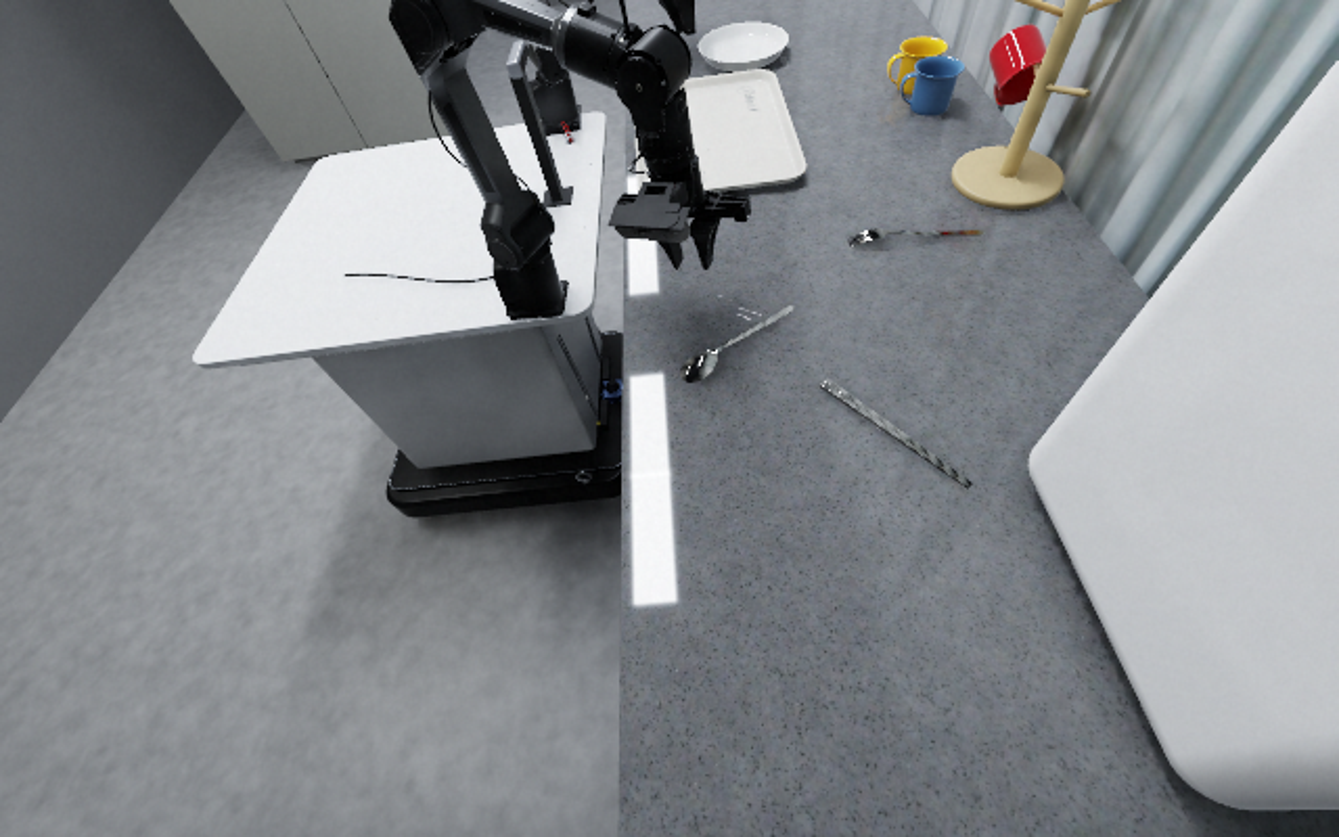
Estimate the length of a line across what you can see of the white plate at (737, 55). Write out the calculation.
Physical size ≈ 17.8 cm
Edges: (698, 47), (784, 47)
Size in the image = 784 - 698 = 86 px
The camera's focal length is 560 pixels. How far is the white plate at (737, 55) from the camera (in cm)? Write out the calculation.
Distance = focal length × physical size / size in the image = 560 × 17.8 / 86 = 115.9 cm
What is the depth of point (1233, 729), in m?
0.348
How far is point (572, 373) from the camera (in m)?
1.327
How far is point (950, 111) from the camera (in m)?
0.969
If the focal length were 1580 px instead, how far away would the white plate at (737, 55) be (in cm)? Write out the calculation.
Distance = focal length × physical size / size in the image = 1580 × 17.8 / 86 = 327.0 cm
